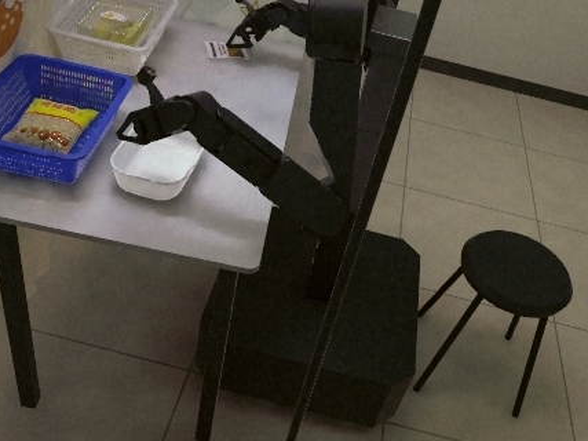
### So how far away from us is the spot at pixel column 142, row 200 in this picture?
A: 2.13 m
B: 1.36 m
B

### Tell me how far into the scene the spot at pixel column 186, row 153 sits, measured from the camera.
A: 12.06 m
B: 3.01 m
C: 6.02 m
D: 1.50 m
D

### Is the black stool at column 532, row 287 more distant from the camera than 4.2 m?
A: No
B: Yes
A

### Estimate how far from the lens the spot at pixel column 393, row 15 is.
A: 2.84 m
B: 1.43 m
B

